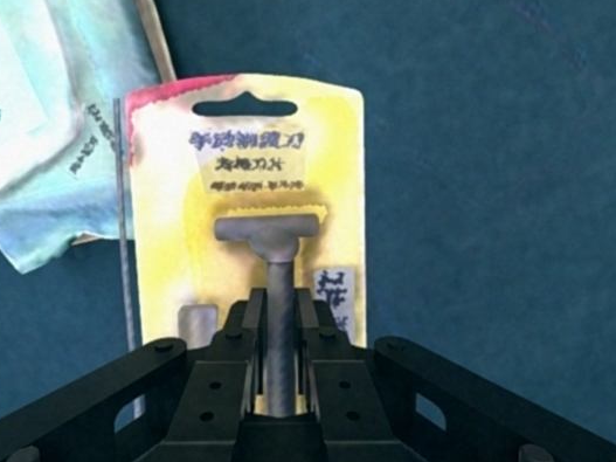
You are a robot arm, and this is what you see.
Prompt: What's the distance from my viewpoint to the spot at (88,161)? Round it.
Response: That's 17 centimeters.

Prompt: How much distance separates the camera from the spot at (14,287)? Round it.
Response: Roughly 27 centimeters from the viewpoint.

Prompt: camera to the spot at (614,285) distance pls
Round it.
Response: It's roughly 30 centimeters from the lens.

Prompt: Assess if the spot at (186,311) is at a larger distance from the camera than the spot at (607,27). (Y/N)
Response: N

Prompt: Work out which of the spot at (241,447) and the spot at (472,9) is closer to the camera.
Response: the spot at (241,447)

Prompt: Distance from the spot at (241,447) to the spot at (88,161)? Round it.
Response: Roughly 15 centimeters in a straight line.

